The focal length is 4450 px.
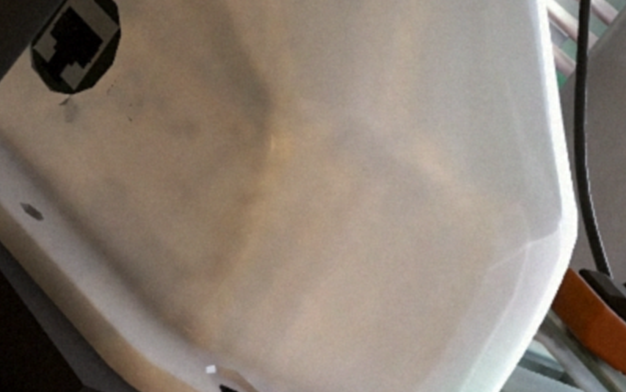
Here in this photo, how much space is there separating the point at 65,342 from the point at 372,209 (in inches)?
2.83

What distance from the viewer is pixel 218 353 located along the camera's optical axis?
89.0 cm

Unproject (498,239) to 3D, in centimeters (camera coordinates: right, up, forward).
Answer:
(3.8, -0.9, 91.8)

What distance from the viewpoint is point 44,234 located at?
0.890 meters

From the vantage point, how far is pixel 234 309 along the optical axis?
0.888m

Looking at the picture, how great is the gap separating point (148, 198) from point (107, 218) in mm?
11

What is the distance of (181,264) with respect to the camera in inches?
35.03

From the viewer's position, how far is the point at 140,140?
35.45 inches

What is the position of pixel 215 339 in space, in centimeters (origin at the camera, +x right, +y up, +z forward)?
(-1.9, -2.9, 88.9)

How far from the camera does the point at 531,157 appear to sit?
92.9 cm

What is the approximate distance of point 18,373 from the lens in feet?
2.829

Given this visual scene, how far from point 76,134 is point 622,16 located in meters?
1.582

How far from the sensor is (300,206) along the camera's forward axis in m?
0.885

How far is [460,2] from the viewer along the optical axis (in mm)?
921

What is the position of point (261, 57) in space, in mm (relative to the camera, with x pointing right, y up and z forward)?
(-10, 28, 888)
